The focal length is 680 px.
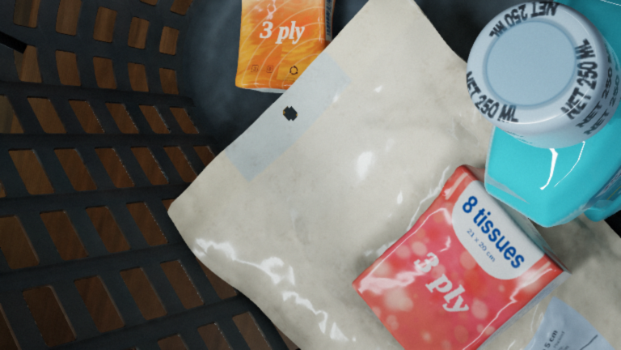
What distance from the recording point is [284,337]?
43.3cm

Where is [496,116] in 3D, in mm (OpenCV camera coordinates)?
(43, -14, 158)

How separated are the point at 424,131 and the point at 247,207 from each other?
0.092 m

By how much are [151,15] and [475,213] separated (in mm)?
238

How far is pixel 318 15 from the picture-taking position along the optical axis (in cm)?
36.8

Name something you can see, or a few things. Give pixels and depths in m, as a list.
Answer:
- red tissue pack (475,250): 0.263 m
- grey plastic basket (202,58): 0.435 m

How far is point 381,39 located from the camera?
1.022 ft

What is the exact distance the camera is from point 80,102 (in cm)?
54.4

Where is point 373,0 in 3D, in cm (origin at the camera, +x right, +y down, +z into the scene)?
(2.9, -8.1, 31.5)

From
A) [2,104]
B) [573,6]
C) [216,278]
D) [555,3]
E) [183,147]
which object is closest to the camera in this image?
[555,3]

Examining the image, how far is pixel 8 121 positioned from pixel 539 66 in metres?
0.548

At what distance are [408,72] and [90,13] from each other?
18.3cm

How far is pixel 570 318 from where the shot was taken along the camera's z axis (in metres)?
0.274

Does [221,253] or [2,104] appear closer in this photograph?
[221,253]

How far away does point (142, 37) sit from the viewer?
19.93 inches

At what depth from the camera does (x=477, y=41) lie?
6.39 inches

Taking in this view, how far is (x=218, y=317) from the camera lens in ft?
1.038

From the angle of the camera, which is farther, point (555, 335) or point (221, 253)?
point (221, 253)
